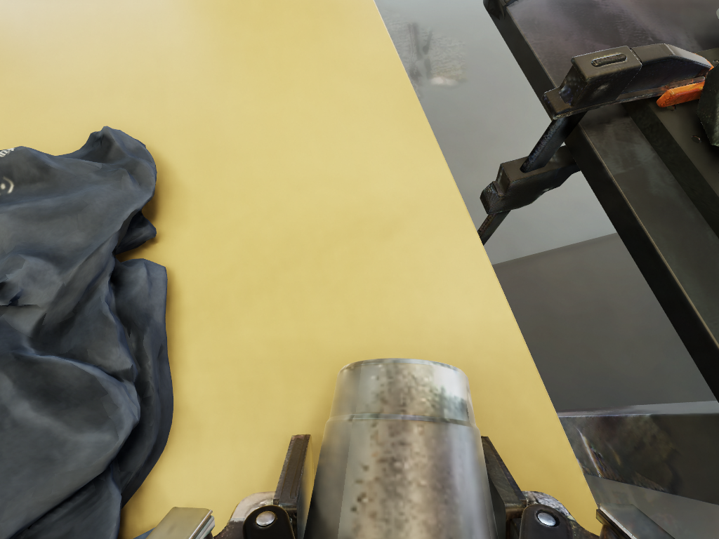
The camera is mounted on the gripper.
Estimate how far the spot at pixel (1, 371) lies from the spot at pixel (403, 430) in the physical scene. The real-world distance between the spot at pixel (403, 430) and the spot at pixel (1, 371) is approximately 6.6 inches.
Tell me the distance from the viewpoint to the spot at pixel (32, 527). The camera sees the spot at pixel (32, 527) at a depth of 5.5 inches.
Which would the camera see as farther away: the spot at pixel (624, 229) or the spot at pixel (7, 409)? Of the spot at pixel (624, 229) and the spot at pixel (7, 409), the one sitting further away is the spot at pixel (624, 229).
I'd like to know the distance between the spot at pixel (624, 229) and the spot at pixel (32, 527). The spot at pixel (624, 229) and the spot at pixel (32, 527) sit about 12.6 inches from each other.
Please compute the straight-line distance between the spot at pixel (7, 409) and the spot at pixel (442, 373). Straight-line distance, the spot at pixel (7, 409) to the spot at pixel (442, 373): 6.7 inches.
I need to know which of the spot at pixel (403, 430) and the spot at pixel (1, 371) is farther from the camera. Between the spot at pixel (1, 371) and the spot at pixel (403, 430), the one that lies farther from the camera is the spot at pixel (1, 371).
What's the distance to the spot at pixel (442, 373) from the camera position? From where the picture was taken, the spot at pixel (442, 373) is about 4.6 inches away.
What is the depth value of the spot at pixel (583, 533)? From where the picture was taken, the spot at pixel (583, 533) is about 3.8 inches away.
